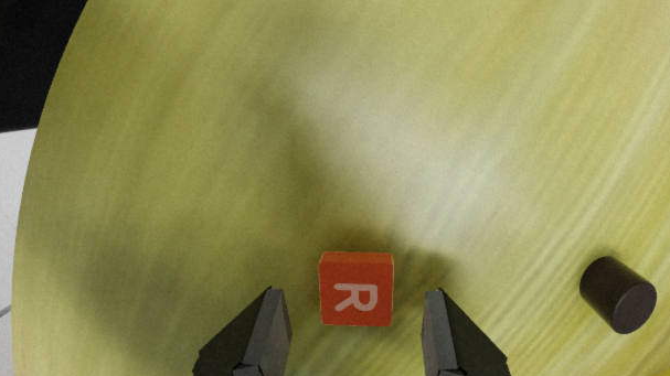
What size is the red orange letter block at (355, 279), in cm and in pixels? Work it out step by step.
True span ~ 3.3 cm
Edges: (355, 252), (355, 326)
Apparent span = 326 - 252 = 74 px
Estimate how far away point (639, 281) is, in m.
0.13
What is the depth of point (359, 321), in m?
0.15
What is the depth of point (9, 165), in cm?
89.8
